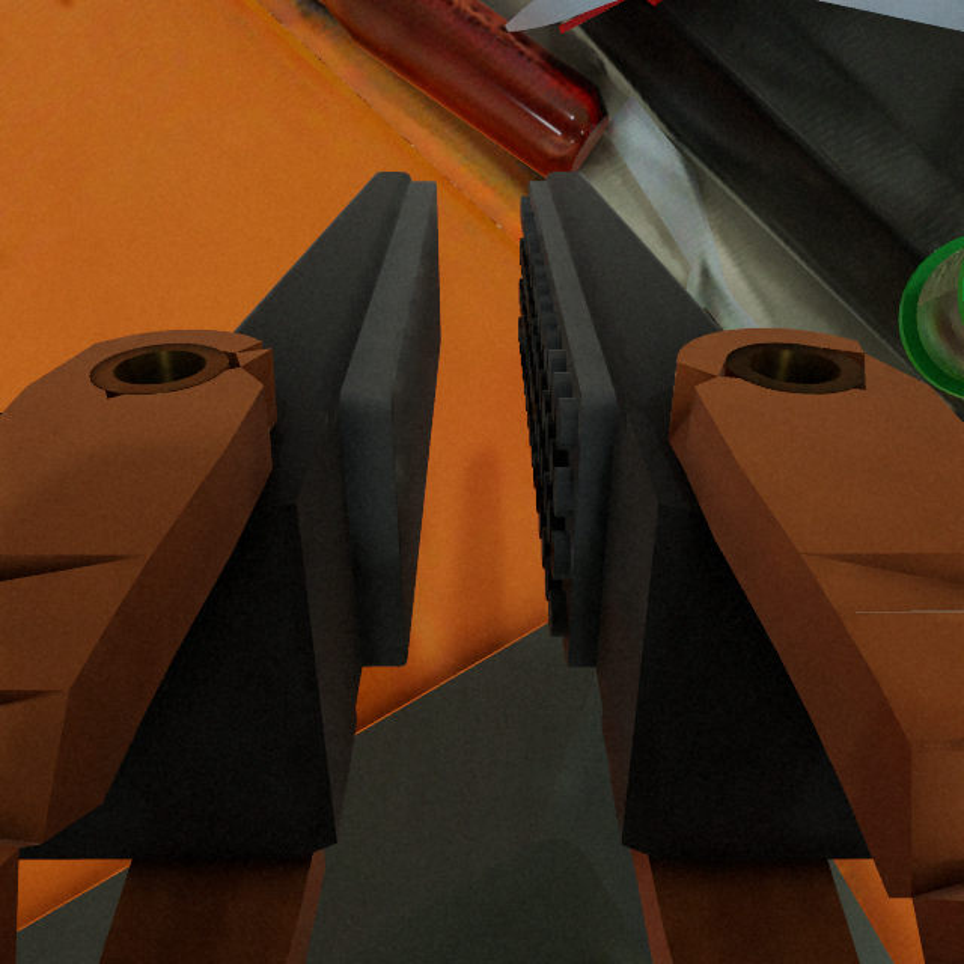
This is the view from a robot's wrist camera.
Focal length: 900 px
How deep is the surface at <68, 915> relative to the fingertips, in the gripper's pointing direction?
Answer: 1.6 cm.
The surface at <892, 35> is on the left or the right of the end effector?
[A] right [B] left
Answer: [A]
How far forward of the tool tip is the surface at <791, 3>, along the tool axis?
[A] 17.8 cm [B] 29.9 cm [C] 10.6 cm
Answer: [C]
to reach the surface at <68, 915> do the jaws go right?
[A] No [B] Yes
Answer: [A]
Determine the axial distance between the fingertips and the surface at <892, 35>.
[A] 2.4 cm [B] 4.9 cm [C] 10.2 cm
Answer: [C]
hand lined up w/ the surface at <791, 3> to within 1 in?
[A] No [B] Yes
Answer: [A]
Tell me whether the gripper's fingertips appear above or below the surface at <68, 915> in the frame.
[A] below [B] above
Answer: [B]
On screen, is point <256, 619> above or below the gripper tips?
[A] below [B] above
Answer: [A]
